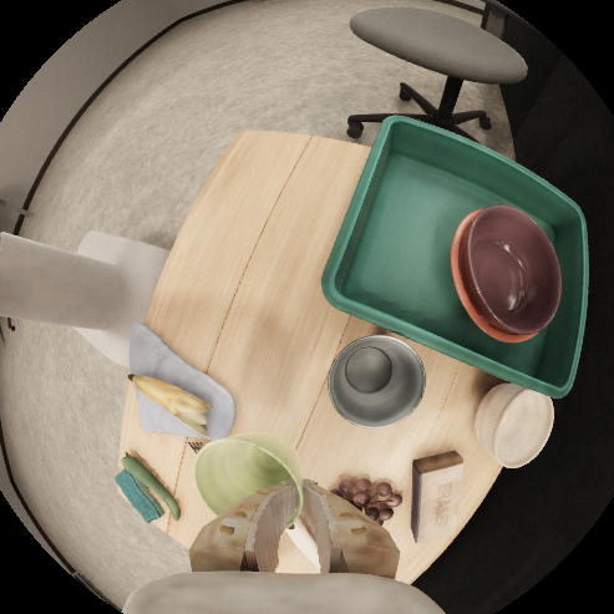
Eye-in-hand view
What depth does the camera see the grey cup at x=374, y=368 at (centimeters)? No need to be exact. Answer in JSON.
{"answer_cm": 28}
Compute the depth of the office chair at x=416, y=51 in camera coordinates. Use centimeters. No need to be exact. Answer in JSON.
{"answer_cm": 27}
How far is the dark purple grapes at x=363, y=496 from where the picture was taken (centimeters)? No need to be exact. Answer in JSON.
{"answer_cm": 23}
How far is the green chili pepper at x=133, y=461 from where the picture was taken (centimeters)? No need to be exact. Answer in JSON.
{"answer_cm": 30}
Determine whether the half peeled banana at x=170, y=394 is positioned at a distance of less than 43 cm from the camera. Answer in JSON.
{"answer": true}
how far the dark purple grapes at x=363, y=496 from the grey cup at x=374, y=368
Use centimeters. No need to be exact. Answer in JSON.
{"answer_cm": 16}
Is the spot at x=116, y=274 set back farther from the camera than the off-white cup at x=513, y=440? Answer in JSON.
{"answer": true}
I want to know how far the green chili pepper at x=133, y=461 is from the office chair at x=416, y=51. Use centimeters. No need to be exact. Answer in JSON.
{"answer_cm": 94}
